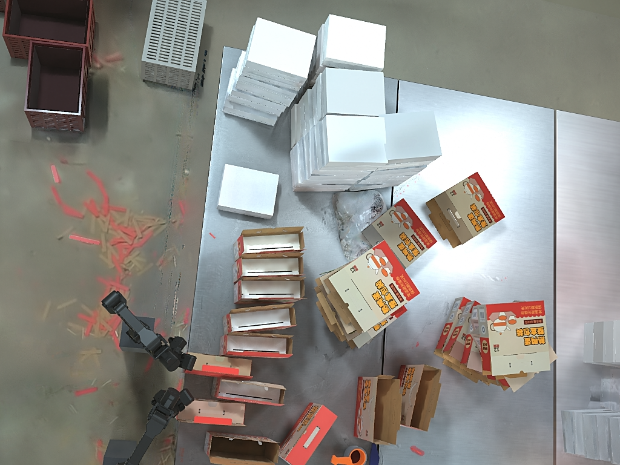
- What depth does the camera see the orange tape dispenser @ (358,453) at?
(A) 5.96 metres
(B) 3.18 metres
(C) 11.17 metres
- B
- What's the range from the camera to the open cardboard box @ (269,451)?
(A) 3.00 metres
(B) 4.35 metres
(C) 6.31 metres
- A
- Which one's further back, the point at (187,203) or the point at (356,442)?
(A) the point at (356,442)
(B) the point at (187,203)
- B
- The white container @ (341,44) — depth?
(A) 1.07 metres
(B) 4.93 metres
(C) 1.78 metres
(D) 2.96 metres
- D
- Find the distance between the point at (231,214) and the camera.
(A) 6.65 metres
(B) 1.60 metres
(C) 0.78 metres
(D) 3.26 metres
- D
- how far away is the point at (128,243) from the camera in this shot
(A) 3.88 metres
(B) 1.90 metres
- A
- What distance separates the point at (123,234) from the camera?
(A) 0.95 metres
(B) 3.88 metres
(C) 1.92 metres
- B
